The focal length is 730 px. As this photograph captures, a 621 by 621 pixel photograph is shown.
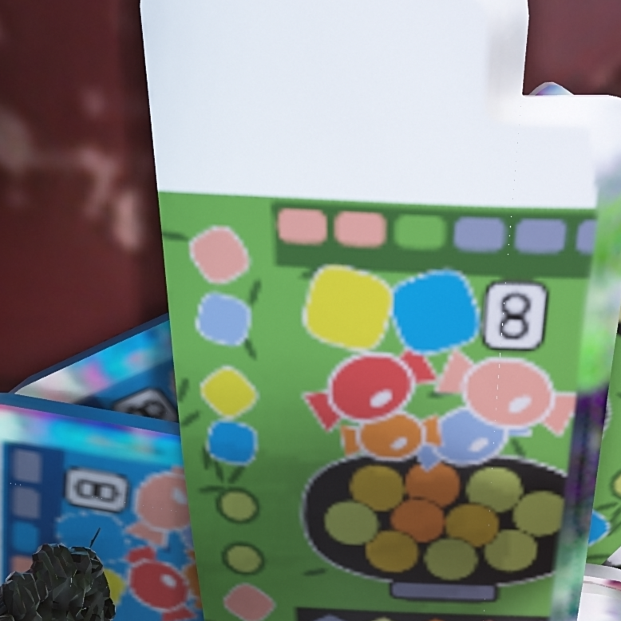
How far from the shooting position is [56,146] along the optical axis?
103mm

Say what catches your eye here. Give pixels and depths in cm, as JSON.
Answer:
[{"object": "flat green box", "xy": [417, 413], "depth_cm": 10.4}]

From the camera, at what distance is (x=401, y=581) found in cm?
11.6

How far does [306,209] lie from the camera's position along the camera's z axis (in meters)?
0.094

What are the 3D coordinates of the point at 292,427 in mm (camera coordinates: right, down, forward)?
(-3, 17, 107)

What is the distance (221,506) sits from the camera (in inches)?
4.45

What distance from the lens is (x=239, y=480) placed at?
11.1 cm

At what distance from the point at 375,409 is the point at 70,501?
5.2cm

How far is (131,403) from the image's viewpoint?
0.121 metres

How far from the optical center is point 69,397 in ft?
0.395

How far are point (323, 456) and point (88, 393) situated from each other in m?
0.040

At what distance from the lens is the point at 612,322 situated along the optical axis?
0.318 feet

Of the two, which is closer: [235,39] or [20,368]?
[235,39]

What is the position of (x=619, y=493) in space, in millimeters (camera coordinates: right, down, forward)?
(49, 29, 117)

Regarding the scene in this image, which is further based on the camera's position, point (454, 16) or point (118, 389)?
point (118, 389)

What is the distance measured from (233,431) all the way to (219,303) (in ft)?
0.066

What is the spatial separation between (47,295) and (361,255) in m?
0.051
